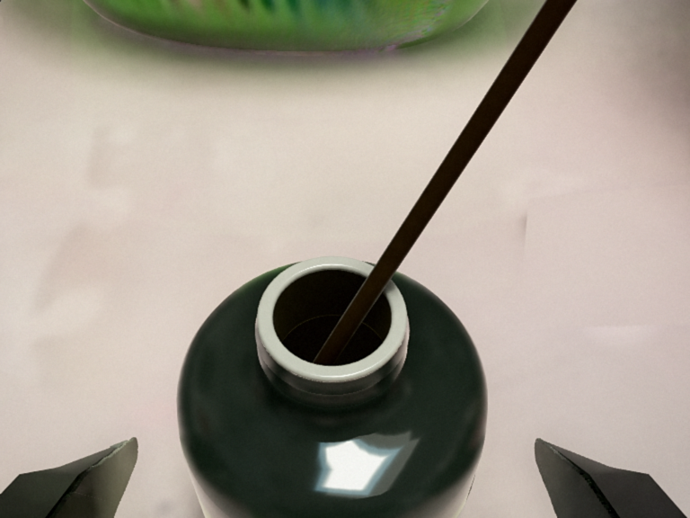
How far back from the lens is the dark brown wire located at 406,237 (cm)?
12.0 centimetres or so.
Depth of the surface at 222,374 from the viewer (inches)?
About 5.4 inches.
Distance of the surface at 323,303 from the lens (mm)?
Close to 140 millimetres.
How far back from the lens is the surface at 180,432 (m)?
I'd estimate 0.138 metres.
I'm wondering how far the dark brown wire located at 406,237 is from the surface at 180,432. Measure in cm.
approx 5.5 centimetres
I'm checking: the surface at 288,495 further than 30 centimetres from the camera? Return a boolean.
false
